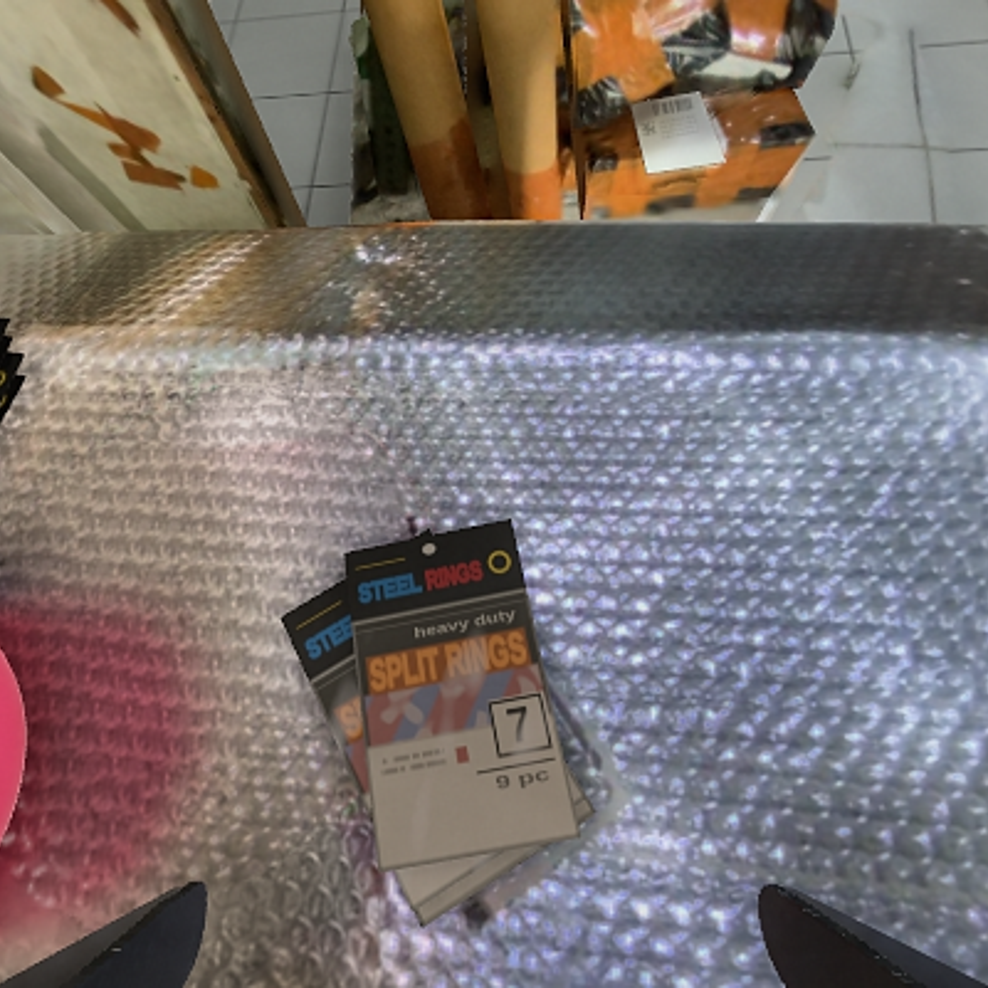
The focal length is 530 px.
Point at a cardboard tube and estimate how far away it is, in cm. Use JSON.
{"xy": [408, 62], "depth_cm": 52.0}
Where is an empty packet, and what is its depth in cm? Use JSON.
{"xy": [305, 628], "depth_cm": 20.6}
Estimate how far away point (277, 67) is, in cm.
142.7
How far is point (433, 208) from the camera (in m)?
0.624
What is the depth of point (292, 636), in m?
0.205
